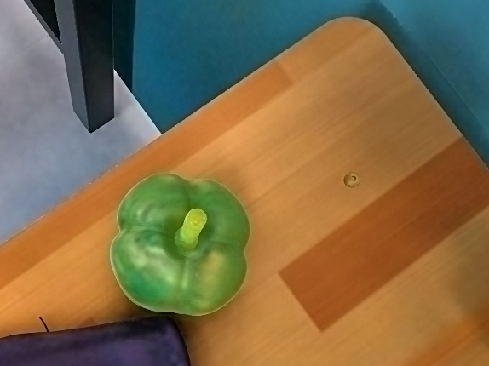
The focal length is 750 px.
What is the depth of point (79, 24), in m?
0.582
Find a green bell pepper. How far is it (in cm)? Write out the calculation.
Pixel: (164, 214)
Edges: (170, 311), (191, 179)
Size in pixels = √((191 - 170)² + (311 - 179)²) = 134 px
Actual size ≈ 4.5 cm
Depth = focal length × actual size / size in pixels = 750 × 4.5 / 134 = 25.2 cm
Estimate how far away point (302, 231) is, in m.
0.304
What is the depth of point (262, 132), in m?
0.310
